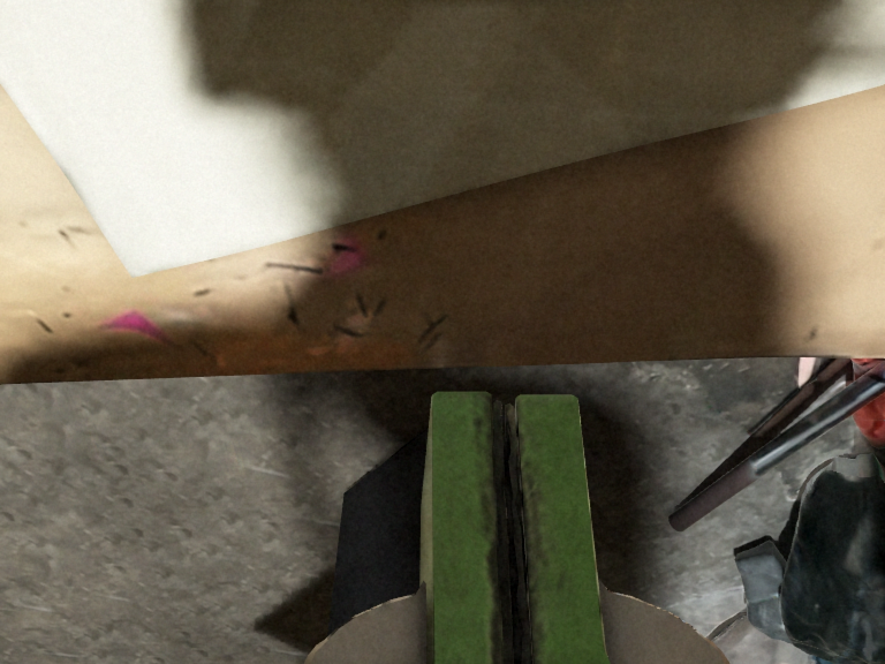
**Euclidean distance, fingertips → the point at x=88, y=141?**
The fingertips are 16.7 centimeters from the point at x=88, y=141.

**What's the distance from the claw tips to the point at x=580, y=145?**
Approximately 13.6 centimeters.

**What's the left-right separation from the fingertips to the point at x=312, y=108?**
It's 4.0 centimeters left.

**how far till the fingertips are even with the point at x=312, y=108**
That'd be 13.0 centimeters.

